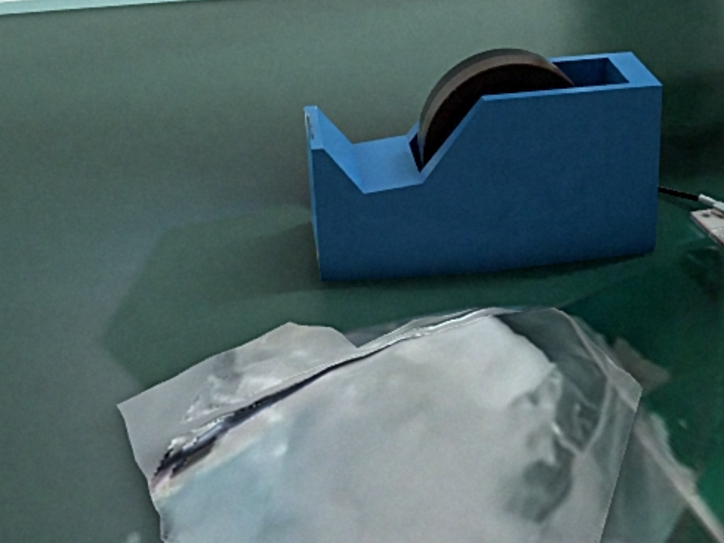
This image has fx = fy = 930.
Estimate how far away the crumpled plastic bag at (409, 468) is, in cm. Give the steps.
Physical size ≈ 19.4 cm
Edge pixels: (137, 463), (618, 473)
Size in the image = √((618 − 137)² + (473 − 463)²) = 481 px
Depth = focal length × physical size / size in the image = 930 × 19.4 / 481 = 37.5 cm
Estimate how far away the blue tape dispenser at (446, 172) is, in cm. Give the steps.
Physical size ≈ 18.5 cm
Edge pixels: (309, 189), (660, 147)
Size in the image = √((660 − 309)² + (189 − 147)²) = 354 px
Depth = focal length × physical size / size in the image = 930 × 18.5 / 354 = 48.6 cm
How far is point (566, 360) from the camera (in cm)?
43.1
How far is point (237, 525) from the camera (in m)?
0.34
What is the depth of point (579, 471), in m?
0.38
